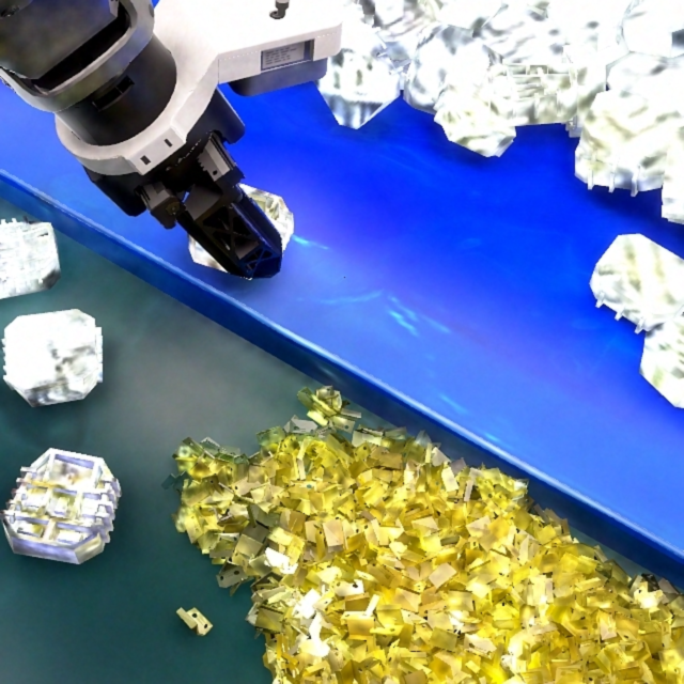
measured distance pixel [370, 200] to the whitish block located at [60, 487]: 219 millimetres
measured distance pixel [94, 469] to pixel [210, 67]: 181 millimetres
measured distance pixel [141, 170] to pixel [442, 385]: 169 millimetres
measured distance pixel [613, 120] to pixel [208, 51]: 229 millimetres
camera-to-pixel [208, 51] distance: 392 millimetres
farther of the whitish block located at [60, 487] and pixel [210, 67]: the whitish block located at [60, 487]
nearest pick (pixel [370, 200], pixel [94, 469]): pixel [94, 469]
